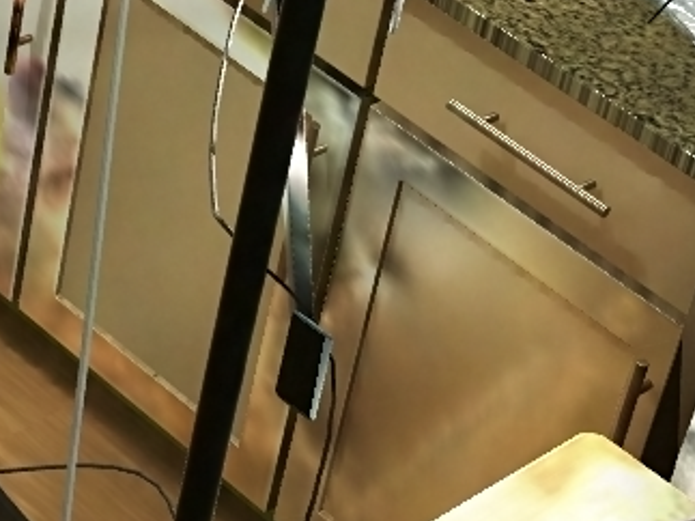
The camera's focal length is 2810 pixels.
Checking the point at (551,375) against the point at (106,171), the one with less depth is the point at (106,171).
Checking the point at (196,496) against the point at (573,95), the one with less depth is the point at (196,496).
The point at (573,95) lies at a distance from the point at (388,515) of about 0.62 meters.
